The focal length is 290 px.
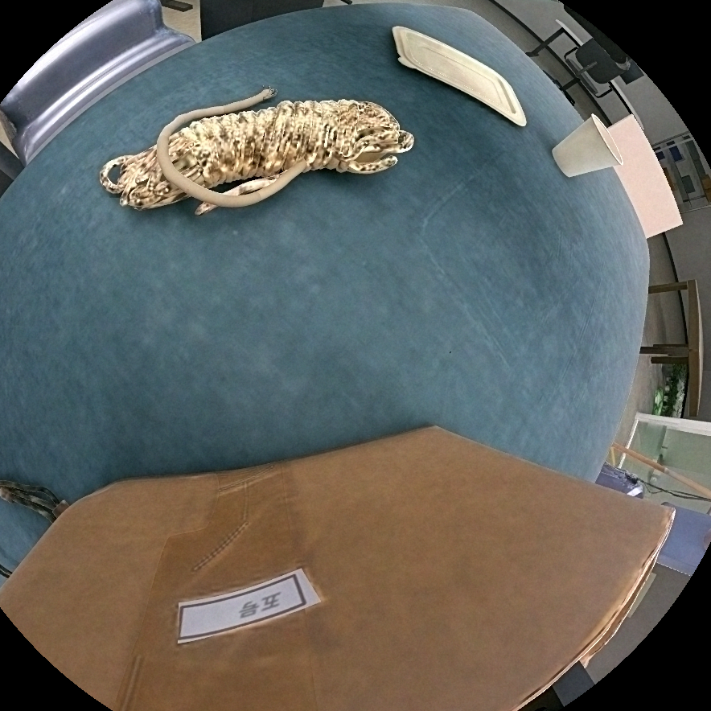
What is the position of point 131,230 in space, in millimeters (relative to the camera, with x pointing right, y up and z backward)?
(-132, 76, -124)

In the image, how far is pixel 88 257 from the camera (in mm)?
114

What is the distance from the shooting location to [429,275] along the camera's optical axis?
0.19m

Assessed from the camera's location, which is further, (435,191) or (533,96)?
(533,96)

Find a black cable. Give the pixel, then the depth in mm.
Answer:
(51, 495), 99 mm

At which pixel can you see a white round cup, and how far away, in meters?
(575, 159), 0.234 meters

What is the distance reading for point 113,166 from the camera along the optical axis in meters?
0.10

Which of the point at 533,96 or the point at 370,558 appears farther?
the point at 533,96

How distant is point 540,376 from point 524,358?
0.03 metres

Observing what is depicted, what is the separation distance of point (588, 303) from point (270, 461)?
0.37 metres

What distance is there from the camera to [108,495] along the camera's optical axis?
101 mm

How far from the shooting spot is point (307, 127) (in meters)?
0.12

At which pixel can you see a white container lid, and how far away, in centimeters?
(411, 42), 19.1 centimeters

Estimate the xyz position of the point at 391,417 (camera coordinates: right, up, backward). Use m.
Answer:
(0.023, -0.039, -0.179)

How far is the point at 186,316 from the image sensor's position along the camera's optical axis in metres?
0.14

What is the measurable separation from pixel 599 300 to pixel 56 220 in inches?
21.67

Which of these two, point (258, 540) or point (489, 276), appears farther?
point (489, 276)

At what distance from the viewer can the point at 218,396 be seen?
145 millimetres

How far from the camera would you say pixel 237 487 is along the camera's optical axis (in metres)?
0.12

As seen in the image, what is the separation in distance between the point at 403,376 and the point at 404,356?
0.040 feet
